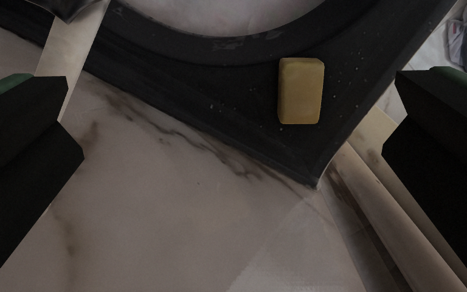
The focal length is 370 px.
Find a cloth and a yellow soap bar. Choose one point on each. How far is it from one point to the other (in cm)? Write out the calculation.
Cloth: at (456, 32), depth ≈ 120.7 cm
Yellow soap bar: at (306, 76), depth ≈ 39.7 cm
Gap in the image plane ≈ 72.4 cm
Depth gap = 120.7 − 39.7 = 81.0 cm
Distance = √(gap in the image plane² + depth gap²) = √(72.4² + 81.0²) = 108.6 cm
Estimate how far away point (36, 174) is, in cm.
7.3
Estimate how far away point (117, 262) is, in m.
0.199
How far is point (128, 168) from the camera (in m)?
0.277
